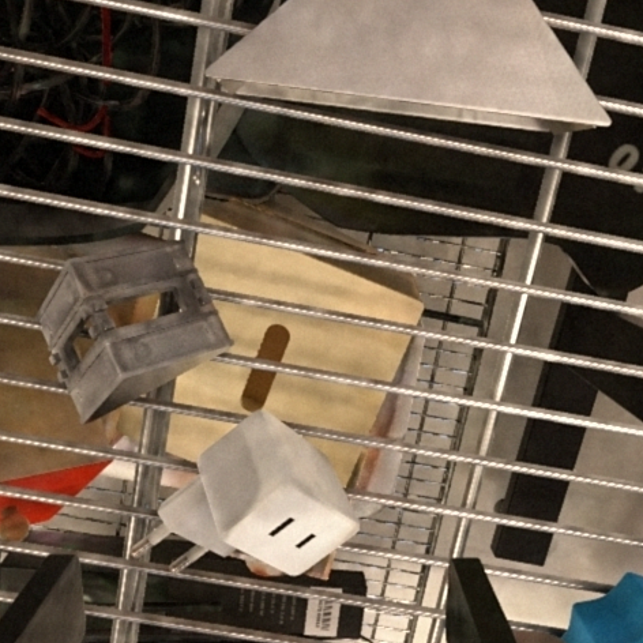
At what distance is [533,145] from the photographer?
1.727 ft

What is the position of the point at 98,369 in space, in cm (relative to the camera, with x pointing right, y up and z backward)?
(-6.5, -1.4, -21.5)

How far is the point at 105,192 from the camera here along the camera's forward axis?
0.441 metres

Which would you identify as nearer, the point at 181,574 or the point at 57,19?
the point at 181,574

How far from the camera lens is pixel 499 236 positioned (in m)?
0.558

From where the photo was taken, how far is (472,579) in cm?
15.8

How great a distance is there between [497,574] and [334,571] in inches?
22.64

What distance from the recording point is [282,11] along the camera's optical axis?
185mm

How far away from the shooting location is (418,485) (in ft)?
3.257

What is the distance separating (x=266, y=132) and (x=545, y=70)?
1.202 feet

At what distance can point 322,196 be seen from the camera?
561mm

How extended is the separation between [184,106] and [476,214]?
264 millimetres

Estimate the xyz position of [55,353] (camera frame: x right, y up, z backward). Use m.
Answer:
(-0.084, -0.010, -0.233)

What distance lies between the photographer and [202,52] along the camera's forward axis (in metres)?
0.224

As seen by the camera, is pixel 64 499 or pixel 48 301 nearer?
pixel 48 301

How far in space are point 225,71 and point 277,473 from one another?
0.108m

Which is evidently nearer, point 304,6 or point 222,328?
point 304,6

